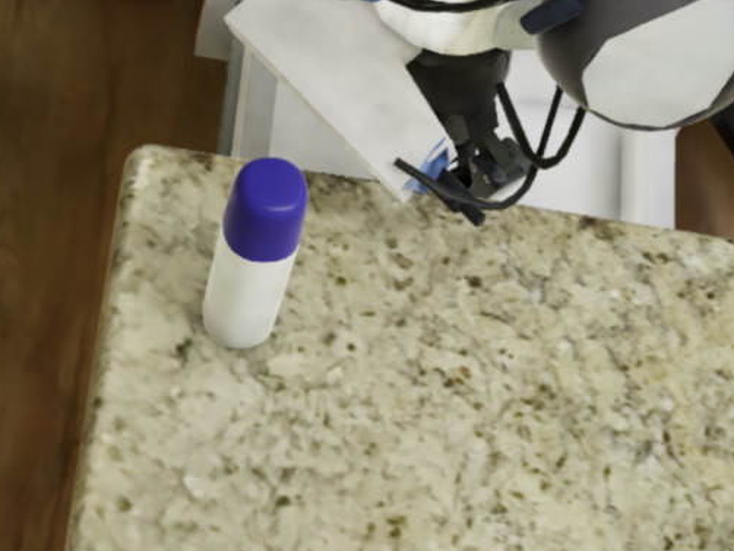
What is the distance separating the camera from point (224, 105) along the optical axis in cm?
140.7

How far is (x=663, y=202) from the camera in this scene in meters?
1.346

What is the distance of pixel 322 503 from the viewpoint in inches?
44.55

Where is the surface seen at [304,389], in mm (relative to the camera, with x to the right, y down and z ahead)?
(-30, 55, 1161)

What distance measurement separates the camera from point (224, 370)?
1158mm

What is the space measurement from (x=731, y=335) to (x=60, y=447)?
93.8 centimetres

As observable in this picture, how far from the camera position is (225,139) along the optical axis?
1.368 m

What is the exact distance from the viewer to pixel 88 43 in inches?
88.99

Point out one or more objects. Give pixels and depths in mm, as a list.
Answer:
- white container (252, 316): 1137 mm

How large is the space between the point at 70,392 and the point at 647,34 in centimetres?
111.7

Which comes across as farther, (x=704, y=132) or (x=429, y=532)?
(x=704, y=132)

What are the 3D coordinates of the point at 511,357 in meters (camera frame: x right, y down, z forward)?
(0.071, 0.041, 1.192)

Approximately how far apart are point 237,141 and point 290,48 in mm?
166

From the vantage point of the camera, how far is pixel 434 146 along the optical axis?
1150 millimetres

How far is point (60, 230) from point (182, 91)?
19.4cm

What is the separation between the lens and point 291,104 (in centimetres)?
139.9

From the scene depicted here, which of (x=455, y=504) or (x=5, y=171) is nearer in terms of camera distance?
(x=455, y=504)

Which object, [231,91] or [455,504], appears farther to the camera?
[231,91]
